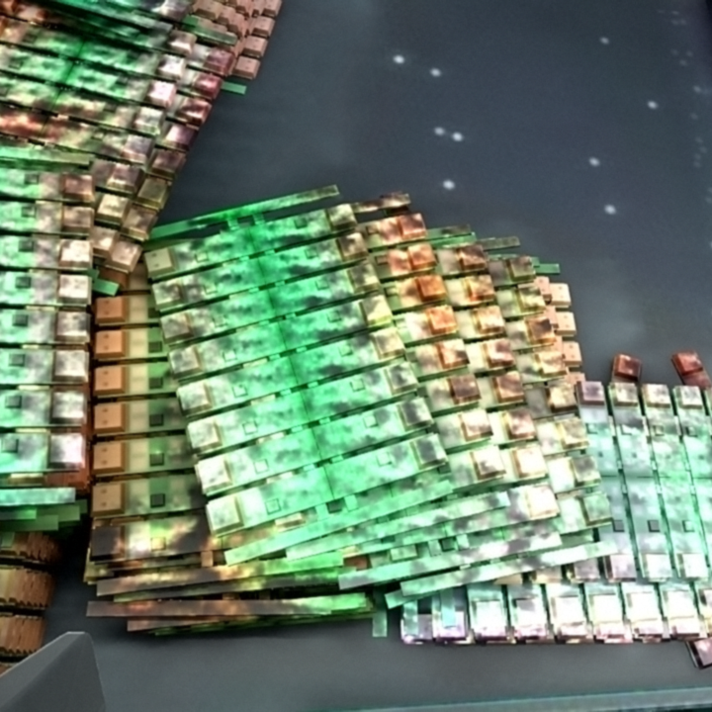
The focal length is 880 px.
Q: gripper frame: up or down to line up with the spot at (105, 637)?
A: In the gripper's own frame, the vertical direction toward the spot at (105, 637) is down.
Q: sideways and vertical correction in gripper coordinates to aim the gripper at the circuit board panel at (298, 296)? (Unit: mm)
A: Shift 42 millimeters to the left and 11 millimeters down.
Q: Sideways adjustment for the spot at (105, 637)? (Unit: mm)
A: 91 millimeters to the left, approximately.
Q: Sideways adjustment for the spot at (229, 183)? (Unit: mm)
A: 74 millimeters to the left, approximately.
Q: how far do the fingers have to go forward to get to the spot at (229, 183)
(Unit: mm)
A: Around 226 millimeters forward.
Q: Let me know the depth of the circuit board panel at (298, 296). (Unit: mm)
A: Looks like 264 millimeters.
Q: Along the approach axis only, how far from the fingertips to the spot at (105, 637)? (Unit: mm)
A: Approx. 99 millimeters.
